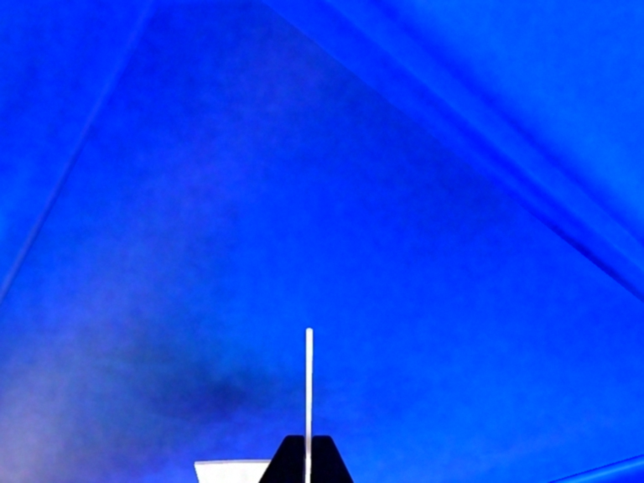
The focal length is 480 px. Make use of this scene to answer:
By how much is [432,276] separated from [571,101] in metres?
0.060

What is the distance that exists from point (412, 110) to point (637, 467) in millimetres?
153

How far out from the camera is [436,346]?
0.105 meters

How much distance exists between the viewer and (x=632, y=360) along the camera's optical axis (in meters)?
0.108

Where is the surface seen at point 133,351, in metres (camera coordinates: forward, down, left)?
(0.107, 0.025, 0.042)

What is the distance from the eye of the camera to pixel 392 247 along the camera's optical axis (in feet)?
0.270

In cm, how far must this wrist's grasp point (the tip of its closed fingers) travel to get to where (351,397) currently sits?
2.4

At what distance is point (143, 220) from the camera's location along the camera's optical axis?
0.256 ft

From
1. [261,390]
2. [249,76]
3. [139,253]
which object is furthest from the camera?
[261,390]

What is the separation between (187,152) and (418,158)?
1.31 inches

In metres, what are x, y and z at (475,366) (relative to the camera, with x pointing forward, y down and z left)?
(0.111, 0.029, -0.036)

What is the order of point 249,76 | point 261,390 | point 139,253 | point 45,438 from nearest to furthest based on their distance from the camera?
point 249,76, point 139,253, point 261,390, point 45,438

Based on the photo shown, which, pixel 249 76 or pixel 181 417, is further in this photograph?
pixel 181 417

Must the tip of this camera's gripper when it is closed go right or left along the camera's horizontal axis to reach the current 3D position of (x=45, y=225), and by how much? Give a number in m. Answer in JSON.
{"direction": "left", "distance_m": 0.044}

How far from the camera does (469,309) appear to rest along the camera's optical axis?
0.312 feet

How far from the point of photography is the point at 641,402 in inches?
4.85

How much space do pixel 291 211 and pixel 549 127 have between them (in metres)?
0.050

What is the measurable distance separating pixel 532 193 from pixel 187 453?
13.0cm

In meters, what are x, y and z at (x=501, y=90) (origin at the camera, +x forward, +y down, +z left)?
(0.029, -0.009, -0.011)

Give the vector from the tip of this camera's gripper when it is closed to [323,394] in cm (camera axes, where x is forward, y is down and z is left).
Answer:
(2.1, -0.4, -0.3)

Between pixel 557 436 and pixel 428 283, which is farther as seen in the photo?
pixel 557 436

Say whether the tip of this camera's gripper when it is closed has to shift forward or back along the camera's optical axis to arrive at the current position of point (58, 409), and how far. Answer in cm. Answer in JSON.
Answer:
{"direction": "forward", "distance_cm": 2.8}

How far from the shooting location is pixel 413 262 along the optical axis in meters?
0.085

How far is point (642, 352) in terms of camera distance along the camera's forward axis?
0.348 ft

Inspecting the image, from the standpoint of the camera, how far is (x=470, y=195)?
74 mm

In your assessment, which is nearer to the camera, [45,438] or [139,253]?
[139,253]

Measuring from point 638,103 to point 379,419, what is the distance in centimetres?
11.7
